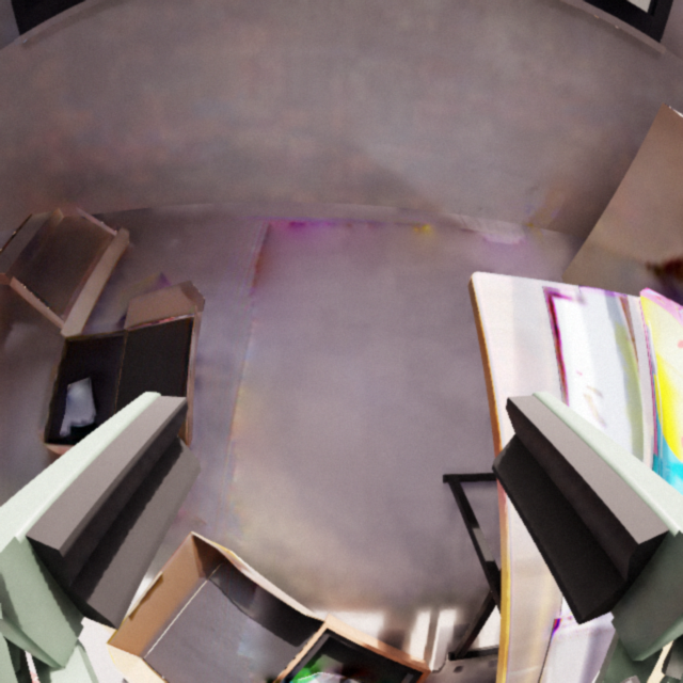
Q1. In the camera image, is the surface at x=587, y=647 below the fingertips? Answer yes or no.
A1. Yes.

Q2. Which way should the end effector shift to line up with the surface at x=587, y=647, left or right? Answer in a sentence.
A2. In the photo, the surface at x=587, y=647 is found to the right of the gripper.

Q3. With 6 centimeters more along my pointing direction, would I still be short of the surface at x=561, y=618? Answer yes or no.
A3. No.

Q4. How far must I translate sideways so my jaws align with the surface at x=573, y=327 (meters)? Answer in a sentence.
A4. The sideways correction needed to align the end effector with the surface at x=573, y=327 is 0.294 meters right.

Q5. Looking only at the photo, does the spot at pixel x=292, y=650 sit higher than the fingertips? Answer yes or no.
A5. No.

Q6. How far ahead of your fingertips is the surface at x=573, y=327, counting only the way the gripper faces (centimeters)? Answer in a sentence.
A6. Looking down the gripper's axis, the fingertips are behind the surface at x=573, y=327 by 28.5 centimeters.

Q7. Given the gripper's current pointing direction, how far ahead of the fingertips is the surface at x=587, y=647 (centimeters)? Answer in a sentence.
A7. Along the tool axis, the surface at x=587, y=647 sits beyond the tool tip by 0.8 centimeters.

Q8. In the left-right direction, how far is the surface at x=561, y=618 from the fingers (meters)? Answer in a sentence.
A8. The sideways correction needed to align the end effector with the surface at x=561, y=618 is 0.201 meters right.

